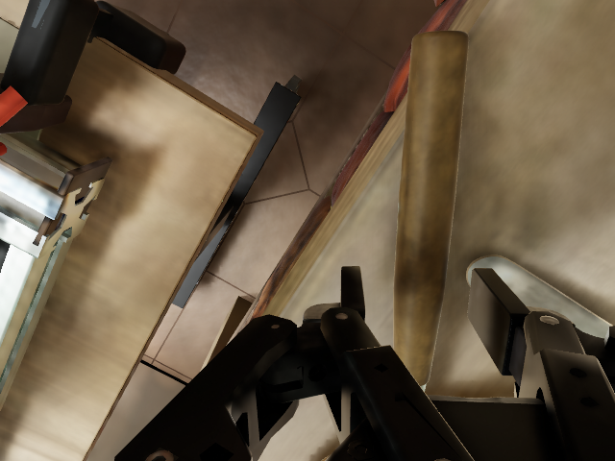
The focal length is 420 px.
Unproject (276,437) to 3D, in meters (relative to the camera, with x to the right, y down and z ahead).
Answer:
(-0.017, 0.110, 0.223)

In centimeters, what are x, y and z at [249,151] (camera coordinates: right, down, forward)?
(-3.3, -4.5, 24.1)

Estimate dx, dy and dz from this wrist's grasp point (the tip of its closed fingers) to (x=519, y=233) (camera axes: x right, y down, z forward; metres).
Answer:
(0.050, -0.021, 0.016)

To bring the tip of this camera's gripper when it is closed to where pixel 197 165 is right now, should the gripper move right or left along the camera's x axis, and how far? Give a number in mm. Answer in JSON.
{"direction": "left", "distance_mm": 105}

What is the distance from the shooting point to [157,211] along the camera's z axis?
25.2cm

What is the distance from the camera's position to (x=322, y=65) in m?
1.017

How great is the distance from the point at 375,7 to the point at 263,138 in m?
0.399

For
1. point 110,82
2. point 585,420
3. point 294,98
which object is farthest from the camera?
point 294,98

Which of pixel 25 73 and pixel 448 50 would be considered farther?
pixel 25 73

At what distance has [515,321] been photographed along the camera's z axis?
0.406 ft

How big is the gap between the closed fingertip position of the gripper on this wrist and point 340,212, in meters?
0.050

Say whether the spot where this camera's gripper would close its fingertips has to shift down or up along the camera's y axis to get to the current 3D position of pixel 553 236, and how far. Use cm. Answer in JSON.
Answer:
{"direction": "up", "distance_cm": 2.0}

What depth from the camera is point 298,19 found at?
98.7 cm

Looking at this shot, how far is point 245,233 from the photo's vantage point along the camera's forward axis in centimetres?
116.5

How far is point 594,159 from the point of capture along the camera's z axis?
0.555 feet

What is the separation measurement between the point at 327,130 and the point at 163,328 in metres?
0.768

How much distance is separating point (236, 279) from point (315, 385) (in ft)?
3.665

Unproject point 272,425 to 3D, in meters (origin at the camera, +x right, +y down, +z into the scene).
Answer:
(-0.009, 0.051, 0.109)

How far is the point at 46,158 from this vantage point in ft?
0.720

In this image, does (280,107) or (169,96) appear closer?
(169,96)

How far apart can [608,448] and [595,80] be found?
0.143 m

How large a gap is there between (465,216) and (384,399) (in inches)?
4.66

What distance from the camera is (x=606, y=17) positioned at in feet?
0.502

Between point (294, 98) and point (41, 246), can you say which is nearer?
point (41, 246)

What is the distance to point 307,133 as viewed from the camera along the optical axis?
1069 mm

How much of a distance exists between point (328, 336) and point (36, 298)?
8.76 inches

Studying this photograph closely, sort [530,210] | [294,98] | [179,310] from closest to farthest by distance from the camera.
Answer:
[530,210]
[294,98]
[179,310]
